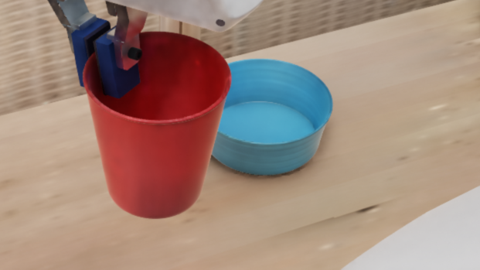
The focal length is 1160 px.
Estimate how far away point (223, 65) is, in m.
0.616
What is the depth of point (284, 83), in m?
1.034
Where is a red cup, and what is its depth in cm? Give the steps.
Location: (175, 94)
Opposite edges: (146, 31), (187, 209)
Apparent size = √((187 - 146)² + (209 - 31)²) = 183 px
True size ≈ 10.0 cm
Distance = focal length × true size / apparent size = 1160 × 10.0 / 183 = 63.4 cm
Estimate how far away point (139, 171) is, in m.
0.604
